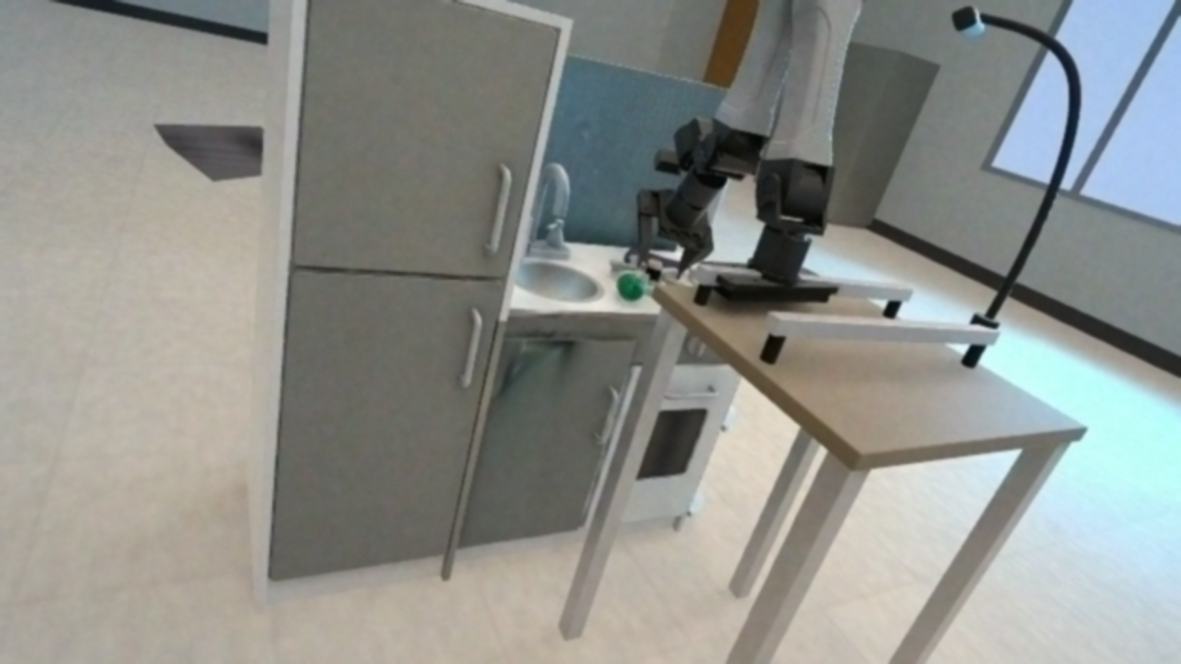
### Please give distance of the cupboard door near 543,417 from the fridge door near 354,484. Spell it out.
Two hundred eighty-nine millimetres

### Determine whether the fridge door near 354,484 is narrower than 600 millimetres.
Yes

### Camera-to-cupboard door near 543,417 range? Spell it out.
One thousand thirty-eight millimetres

